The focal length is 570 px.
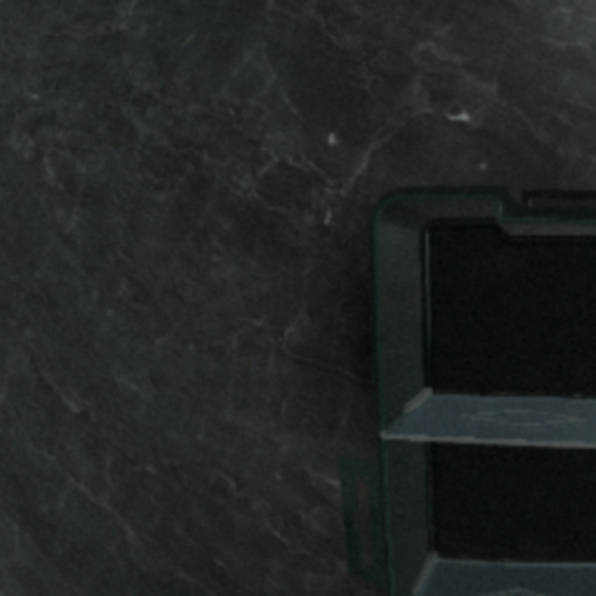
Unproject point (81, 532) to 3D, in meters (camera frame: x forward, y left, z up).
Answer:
(0.278, 0.123, -0.119)

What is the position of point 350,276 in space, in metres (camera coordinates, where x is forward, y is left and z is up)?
(0.207, -0.019, 0.008)

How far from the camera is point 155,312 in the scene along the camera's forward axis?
0.800 feet

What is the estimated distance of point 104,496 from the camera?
0.267 meters

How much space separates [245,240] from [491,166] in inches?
3.82

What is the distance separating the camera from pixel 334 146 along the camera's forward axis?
8.15 inches

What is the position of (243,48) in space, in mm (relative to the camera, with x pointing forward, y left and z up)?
(222, 27, 102)

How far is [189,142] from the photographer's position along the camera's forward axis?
9.18 inches

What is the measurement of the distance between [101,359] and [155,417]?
1.55 inches

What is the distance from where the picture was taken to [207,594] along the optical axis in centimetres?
24.7

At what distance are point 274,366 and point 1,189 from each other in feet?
0.629

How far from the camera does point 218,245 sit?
0.229 meters

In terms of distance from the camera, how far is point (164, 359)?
0.243 m

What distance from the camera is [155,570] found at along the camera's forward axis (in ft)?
0.847

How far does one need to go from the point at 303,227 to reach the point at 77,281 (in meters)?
0.120

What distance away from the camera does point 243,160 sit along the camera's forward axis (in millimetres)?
223
